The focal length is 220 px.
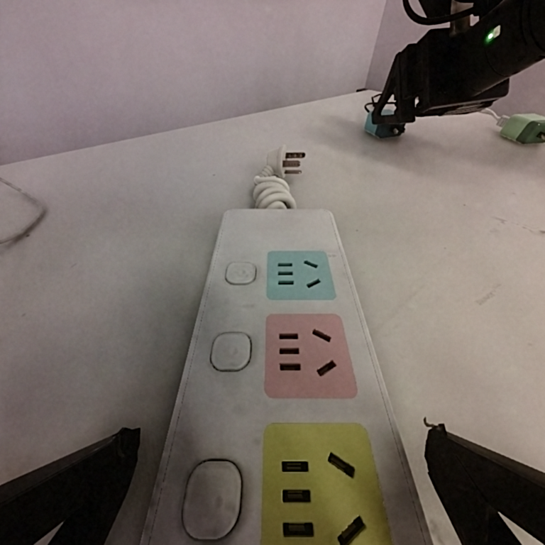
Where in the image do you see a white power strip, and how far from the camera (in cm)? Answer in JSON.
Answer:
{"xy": [292, 421], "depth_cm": 7.3}

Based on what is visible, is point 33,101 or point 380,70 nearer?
point 33,101

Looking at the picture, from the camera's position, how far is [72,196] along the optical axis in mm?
225

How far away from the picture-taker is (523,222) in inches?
7.71

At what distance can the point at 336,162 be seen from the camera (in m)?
0.278

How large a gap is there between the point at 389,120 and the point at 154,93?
0.352 meters

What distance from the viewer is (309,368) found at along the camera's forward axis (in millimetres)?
85

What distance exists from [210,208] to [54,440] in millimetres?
181

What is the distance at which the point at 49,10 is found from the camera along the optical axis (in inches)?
9.67

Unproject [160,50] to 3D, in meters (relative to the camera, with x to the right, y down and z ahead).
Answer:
(-0.164, -0.326, 0.317)

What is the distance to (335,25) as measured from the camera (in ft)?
1.475

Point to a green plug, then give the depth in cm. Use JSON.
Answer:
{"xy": [514, 128], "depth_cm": 32.0}

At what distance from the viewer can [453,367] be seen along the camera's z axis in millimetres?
115

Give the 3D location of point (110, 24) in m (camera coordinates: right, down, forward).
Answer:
(-0.207, -0.317, 0.277)

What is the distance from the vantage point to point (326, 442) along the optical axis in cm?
7.0

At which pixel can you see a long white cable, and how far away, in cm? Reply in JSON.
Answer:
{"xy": [25, 194], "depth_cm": 21.1}

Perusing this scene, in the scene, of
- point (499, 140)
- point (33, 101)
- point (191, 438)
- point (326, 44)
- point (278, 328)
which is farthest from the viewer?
point (326, 44)

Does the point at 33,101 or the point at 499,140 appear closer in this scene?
the point at 33,101

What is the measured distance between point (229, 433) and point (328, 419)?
1.32 inches

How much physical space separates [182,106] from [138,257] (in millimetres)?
348
